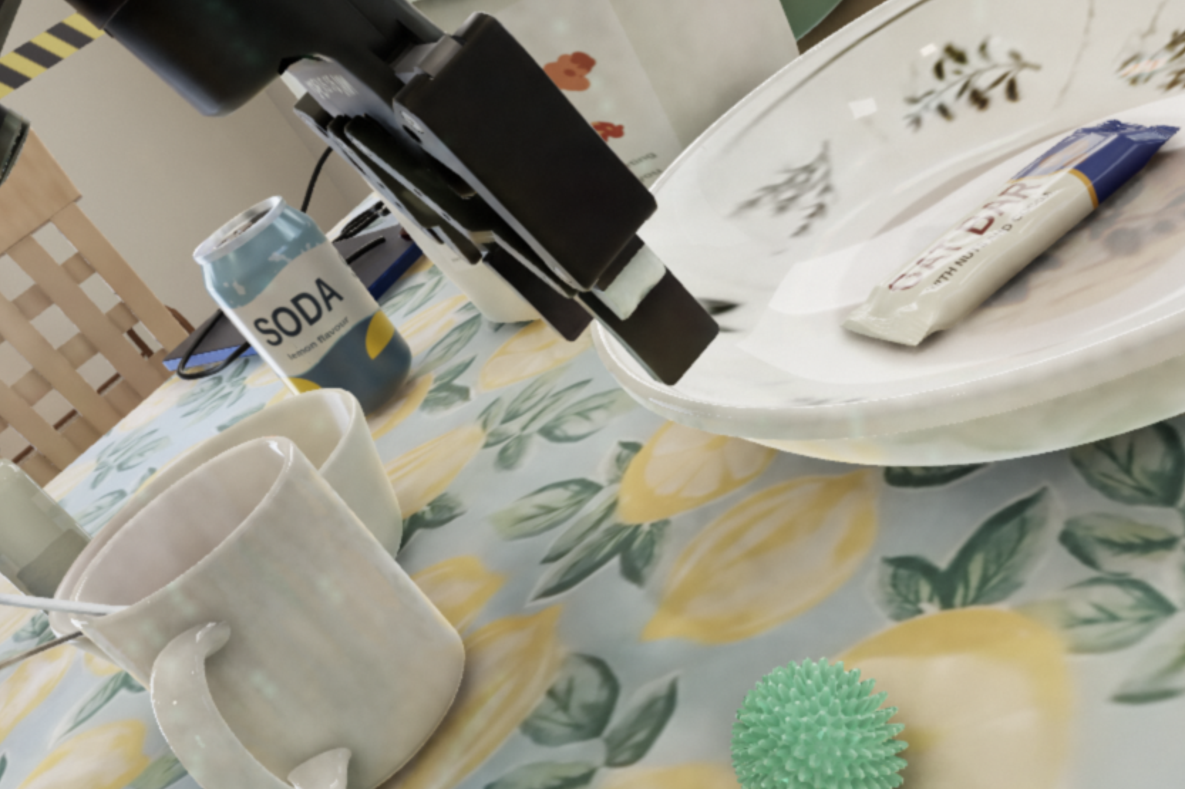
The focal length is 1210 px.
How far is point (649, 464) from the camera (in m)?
0.475
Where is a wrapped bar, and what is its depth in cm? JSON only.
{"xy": [980, 272], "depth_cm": 40.9}
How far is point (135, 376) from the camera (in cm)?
130.5
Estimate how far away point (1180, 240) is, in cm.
38.8
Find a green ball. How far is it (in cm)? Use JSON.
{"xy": [814, 776], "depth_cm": 27.2}
